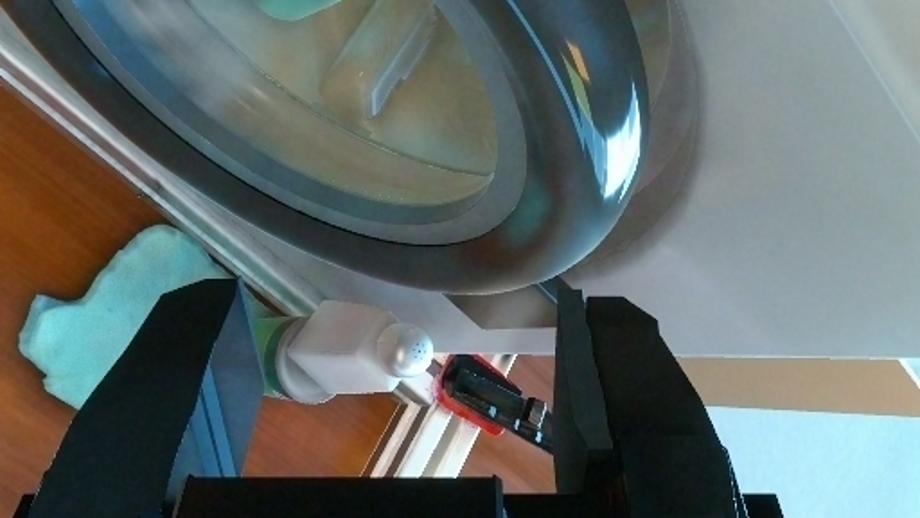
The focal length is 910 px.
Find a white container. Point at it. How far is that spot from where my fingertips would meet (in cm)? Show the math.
Where the fingertips would meet: at (403, 327), depth: about 15.4 cm
White container: at (342, 353), depth: about 42.5 cm
Forward = object depth - fingertip depth = 42.5 - 15.4 = 27.1 cm
Right of the fingertips: about -4.5 cm
Down from the fingertips: about 3.2 cm
Distance = sqrt(forward^2 + right^2 + down^2) = sqrt(27.1^2 + (-4.5)^2 + 3.2^2) = 27.7 cm
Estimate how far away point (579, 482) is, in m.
0.123
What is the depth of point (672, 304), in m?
0.334
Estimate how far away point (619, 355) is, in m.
0.133
